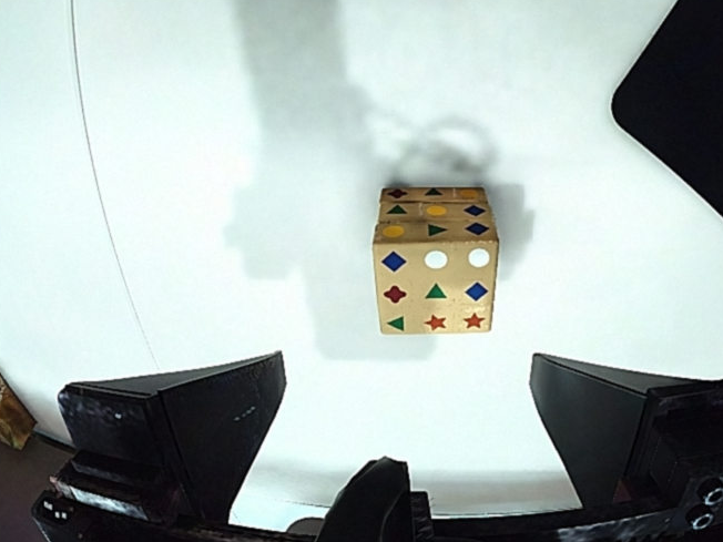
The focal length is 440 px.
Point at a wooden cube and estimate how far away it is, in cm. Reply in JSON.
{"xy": [424, 290], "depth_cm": 20.7}
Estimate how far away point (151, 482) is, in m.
0.070
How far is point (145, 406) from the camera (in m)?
0.073
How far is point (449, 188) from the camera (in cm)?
24.0
